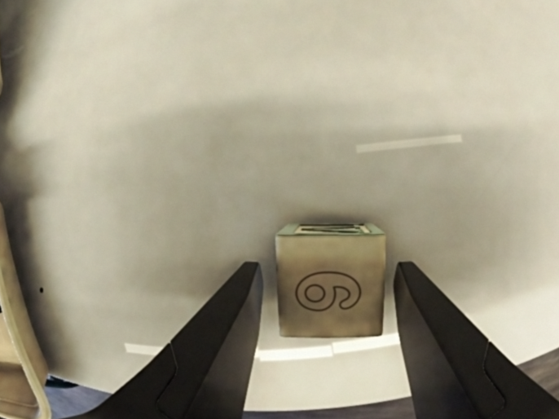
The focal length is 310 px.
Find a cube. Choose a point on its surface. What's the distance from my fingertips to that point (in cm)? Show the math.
Where the fingertips would meet: pixel (328, 275), depth ≈ 8.6 cm
Cube: pixel (325, 258), depth ≈ 8.1 cm
Forward = object depth - fingertip depth = 8.1 - 8.6 = -0.5 cm
Right of the fingertips ≈ -0.1 cm
Down from the fingertips ≈ -0.6 cm
Total distance = √(forward² + right² + down²) = √((-0.5)² + (-0.1)² + (-0.6)²) = 0.8 cm
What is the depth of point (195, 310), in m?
0.111
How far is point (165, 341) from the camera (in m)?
0.110
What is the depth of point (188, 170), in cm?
11.4
